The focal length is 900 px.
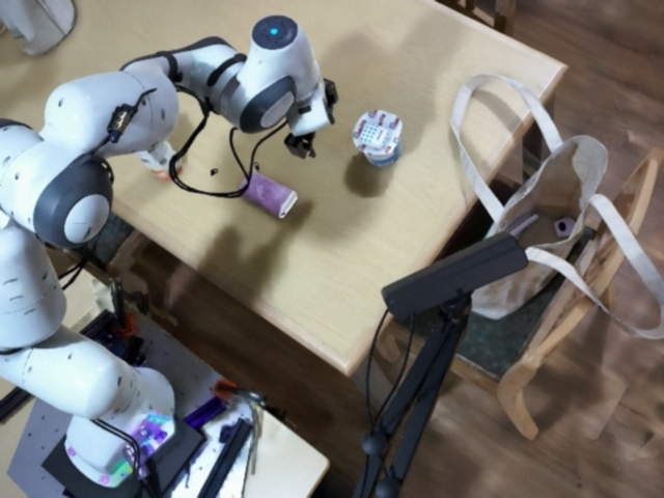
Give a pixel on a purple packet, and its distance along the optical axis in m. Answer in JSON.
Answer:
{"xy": [261, 191], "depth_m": 1.815}

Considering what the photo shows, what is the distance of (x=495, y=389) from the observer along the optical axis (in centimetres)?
193.7

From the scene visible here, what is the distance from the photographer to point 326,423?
2426 mm

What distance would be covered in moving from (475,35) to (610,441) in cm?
109.0

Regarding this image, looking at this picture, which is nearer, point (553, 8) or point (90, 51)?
point (90, 51)

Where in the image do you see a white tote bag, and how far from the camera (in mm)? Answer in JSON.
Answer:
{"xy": [585, 163], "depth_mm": 1762}

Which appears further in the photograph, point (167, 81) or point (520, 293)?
point (520, 293)

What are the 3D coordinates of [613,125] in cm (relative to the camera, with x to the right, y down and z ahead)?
(80.6, -35.5, 256.5)

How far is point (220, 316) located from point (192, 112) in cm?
82.3

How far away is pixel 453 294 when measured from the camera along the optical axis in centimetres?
107.9

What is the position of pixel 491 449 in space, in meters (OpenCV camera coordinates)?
(0.411, 0.519, 2.315)

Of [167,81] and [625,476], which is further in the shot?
[625,476]

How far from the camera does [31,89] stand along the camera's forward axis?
2051mm

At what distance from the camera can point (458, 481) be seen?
230.3cm

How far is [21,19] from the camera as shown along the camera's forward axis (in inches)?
77.83

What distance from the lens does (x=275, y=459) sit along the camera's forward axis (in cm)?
160.9

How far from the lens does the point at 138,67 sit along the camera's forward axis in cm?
123.1

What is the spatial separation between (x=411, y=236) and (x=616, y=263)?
1.294ft

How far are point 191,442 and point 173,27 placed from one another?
95.7 centimetres
